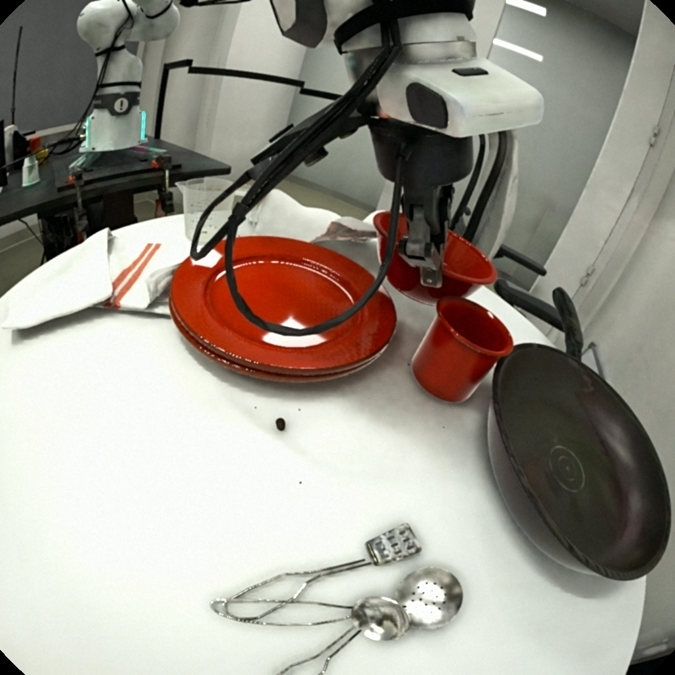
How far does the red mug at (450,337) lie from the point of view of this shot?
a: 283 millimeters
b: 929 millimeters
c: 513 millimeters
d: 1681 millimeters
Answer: a
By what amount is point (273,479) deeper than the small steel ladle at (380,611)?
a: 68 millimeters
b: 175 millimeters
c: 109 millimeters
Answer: a
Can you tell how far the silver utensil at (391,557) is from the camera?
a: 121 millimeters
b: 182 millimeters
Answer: b
